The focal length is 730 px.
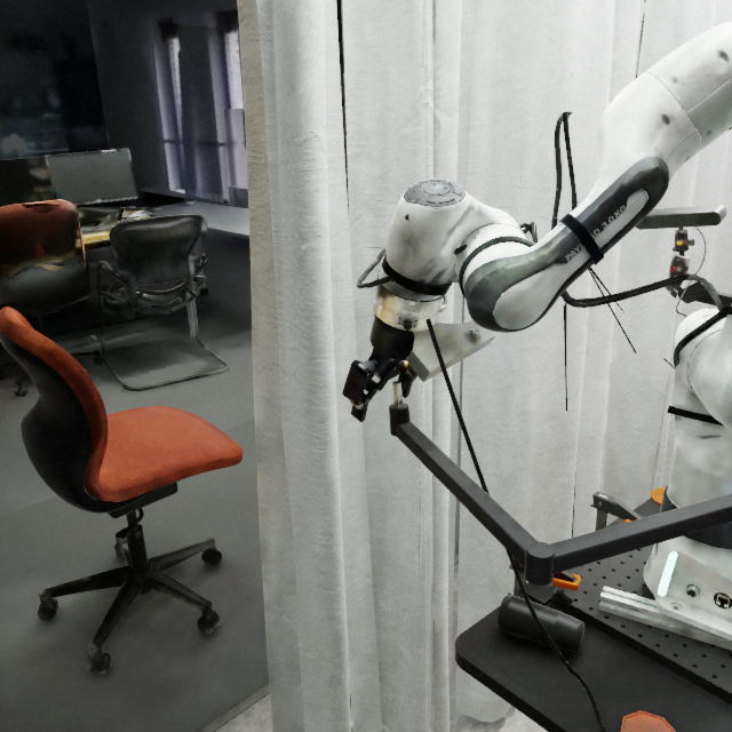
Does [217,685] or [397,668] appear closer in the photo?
[397,668]

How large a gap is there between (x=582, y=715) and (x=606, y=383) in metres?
1.05

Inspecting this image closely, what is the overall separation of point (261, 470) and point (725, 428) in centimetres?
71.5

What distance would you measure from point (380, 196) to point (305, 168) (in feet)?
0.80

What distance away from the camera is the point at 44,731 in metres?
1.94

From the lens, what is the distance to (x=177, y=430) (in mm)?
2354

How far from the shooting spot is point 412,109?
1.18m

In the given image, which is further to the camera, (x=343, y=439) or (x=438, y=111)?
(x=343, y=439)

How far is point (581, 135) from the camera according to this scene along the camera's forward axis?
1.43 m

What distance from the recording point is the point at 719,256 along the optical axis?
7.886ft

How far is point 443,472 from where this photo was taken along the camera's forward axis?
0.69m

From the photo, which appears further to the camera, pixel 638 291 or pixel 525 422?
pixel 525 422

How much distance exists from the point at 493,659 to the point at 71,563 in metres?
2.07

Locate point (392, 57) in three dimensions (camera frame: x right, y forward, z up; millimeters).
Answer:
(43, 1172, 492)

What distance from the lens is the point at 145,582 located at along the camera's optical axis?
7.628 ft

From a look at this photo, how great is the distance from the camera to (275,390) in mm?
1156

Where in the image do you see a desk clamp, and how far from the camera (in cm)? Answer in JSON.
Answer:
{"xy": [617, 508], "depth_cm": 125.3}

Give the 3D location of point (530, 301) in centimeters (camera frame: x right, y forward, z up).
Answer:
(18.4, 82.3, 7.2)

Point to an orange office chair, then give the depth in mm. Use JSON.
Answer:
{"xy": [112, 467], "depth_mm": 2150}
